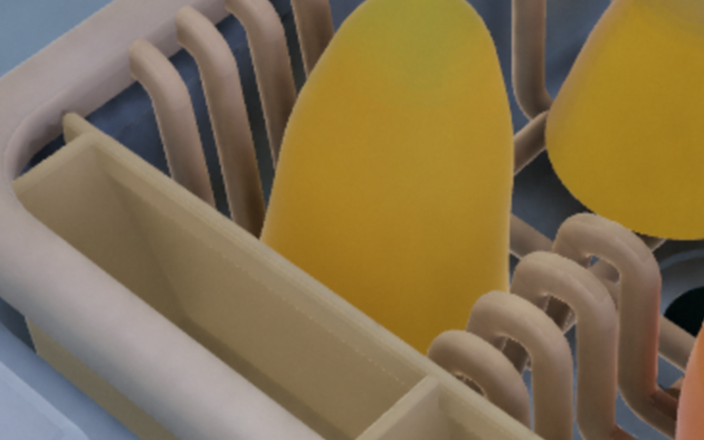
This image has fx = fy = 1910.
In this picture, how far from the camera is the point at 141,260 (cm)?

About 24.8 cm.

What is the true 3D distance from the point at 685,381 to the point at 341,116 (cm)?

About 5.3 cm.

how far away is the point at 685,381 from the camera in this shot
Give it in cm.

About 23.4 cm.

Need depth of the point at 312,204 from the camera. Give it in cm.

About 23.8 cm.

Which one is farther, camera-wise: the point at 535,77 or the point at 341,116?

The point at 535,77.

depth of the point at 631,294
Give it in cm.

About 23.8 cm.

